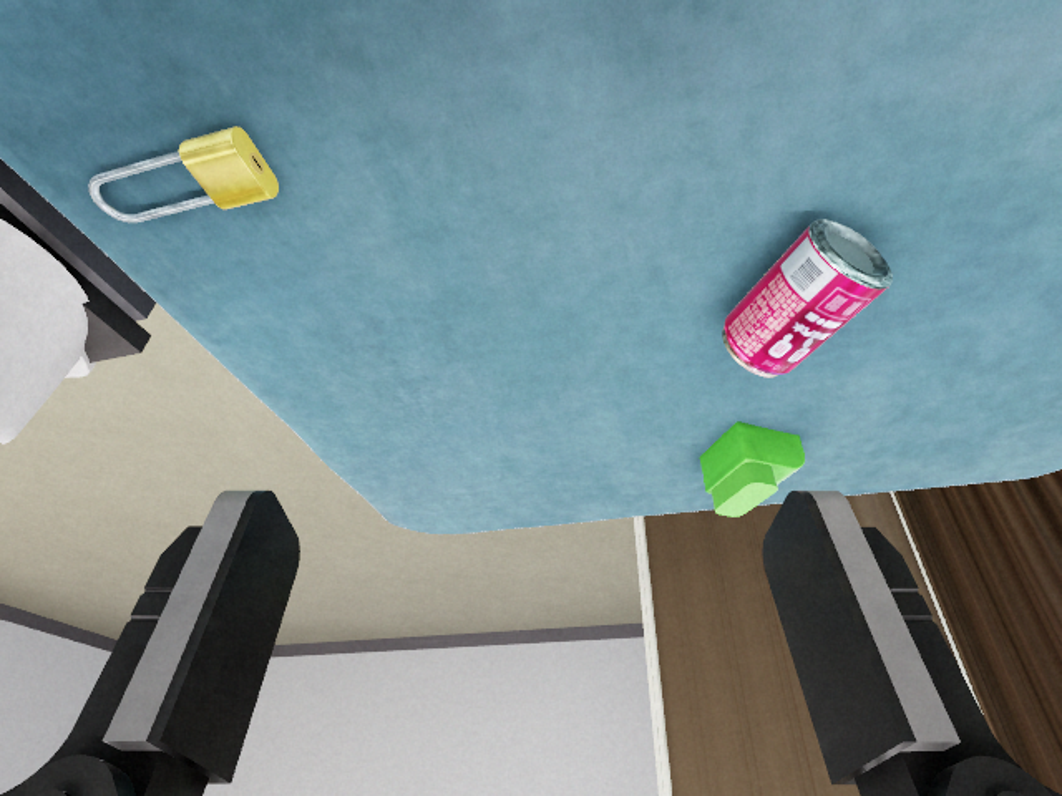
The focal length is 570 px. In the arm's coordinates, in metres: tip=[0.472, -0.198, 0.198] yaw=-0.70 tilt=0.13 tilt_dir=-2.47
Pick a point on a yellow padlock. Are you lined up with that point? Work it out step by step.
Yellow padlock: at (221, 174)
Where the gripper would land: (545, 5)
Error right in the image ≈ -0.166 m
Error up in the image ≈ -0.072 m
Image right, in the arm's axes = (cos(yaw), sin(yaw)) = (cos(-0.70), sin(-0.70)) = (0.765, -0.644)
Image up, in the arm's axes = (-sin(yaw), cos(yaw)) = (0.644, 0.765)
Move = error right × image right + error up × image up = -0.166 × (0.765, -0.644) + (-0.072) × (0.644, 0.765) = (-0.173, 0.052) m
Target = tip + move = (0.472, -0.198) + (-0.173, 0.052) = (0.299, -0.146) m
Length of the move = √((-0.173)² + 0.052²) = 0.181 m
Lined up (within 0.02 m)? 0.181 ≥ 0.02, so no
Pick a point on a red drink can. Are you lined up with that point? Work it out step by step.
Red drink can: at (813, 297)
Where the gripper would land: (545, 5)
Error right in the image ≈ 0.149 m
Error up in the image ≈ -0.119 m
Image right, in the arm's axes = (cos(yaw), sin(yaw)) = (cos(-0.70), sin(-0.70)) = (0.765, -0.644)
Image up, in the arm's axes = (-sin(yaw), cos(yaw)) = (0.644, 0.765)
Move = error right × image right + error up × image up = 0.149 × (0.765, -0.644) + (-0.119) × (0.644, 0.765) = (0.037, -0.187) m
Target = tip + move = (0.472, -0.198) + (0.037, -0.187) = (0.509, -0.385) m
Length of the move = √(0.037² + (-0.187)²) = 0.191 m
Lined up (within 0.02 m)? 0.191 ≥ 0.02, so no
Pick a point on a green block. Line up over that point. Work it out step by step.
Green block: at (742, 470)
Where the gripper would land: (545, 5)
Error right in the image ≈ 0.168 m
Error up in the image ≈ -0.313 m
Image right, in the arm's axes = (cos(yaw), sin(yaw)) = (cos(-0.70), sin(-0.70)) = (0.765, -0.644)
Image up, in the arm's axes = (-sin(yaw), cos(yaw)) = (0.644, 0.765)
Move = error right × image right + error up × image up = 0.168 × (0.765, -0.644) + (-0.313) × (0.644, 0.765) = (-0.073, -0.348) m
Target = tip + move = (0.472, -0.198) + (-0.073, -0.348) = (0.399, -0.546) m
Length of the move = √((-0.073)² + (-0.348)²) = 0.356 m
Lined up before moving (within 0.02 m)? 0.356 ≥ 0.02, so no
